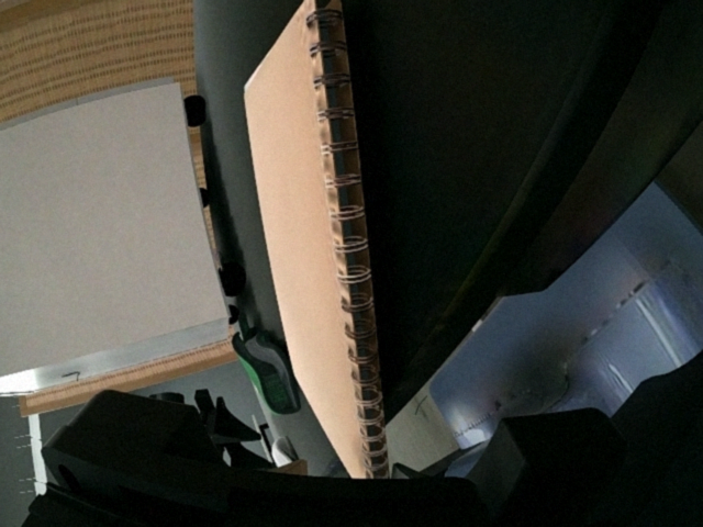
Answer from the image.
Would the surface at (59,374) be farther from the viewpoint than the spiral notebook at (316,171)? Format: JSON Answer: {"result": true}
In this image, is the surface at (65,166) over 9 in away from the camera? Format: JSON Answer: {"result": true}
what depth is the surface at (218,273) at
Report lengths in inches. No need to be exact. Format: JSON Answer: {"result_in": 17}
